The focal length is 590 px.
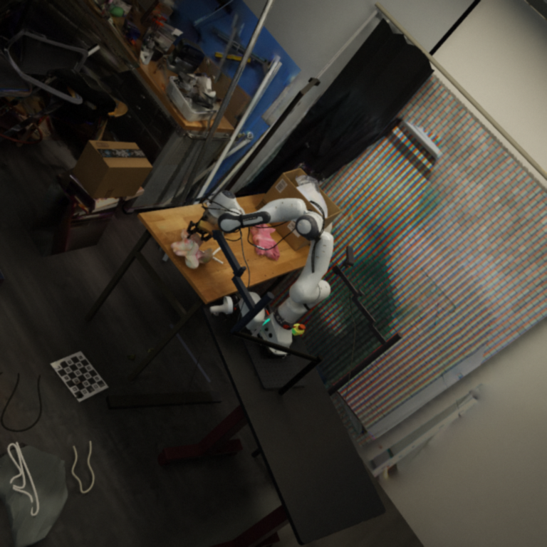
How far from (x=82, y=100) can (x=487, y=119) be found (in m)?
2.377

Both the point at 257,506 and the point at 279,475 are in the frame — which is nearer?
the point at 279,475

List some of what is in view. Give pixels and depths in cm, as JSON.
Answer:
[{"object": "taped cardboard box", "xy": [99, 176], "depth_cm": 332.8}]

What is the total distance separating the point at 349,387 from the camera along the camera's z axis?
4183mm

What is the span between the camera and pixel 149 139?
401.6cm

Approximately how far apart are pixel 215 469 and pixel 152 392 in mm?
577

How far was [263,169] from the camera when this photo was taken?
4.227m

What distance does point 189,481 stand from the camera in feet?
10.636

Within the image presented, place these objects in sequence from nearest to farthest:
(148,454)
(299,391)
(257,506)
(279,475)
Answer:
(279,475)
(299,391)
(148,454)
(257,506)

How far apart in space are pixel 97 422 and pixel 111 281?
0.776 metres

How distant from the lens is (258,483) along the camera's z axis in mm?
3526

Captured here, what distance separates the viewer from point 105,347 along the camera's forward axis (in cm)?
349.3

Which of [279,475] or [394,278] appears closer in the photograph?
[279,475]

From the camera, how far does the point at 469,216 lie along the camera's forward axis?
356.6 centimetres

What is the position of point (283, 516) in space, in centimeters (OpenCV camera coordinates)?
(4.6, 115.5, 281.2)

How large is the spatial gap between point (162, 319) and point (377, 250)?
1.510 m

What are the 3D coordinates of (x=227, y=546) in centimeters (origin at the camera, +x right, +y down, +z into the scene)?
(-23.4, 139.0, 300.7)

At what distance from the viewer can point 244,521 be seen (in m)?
3.290
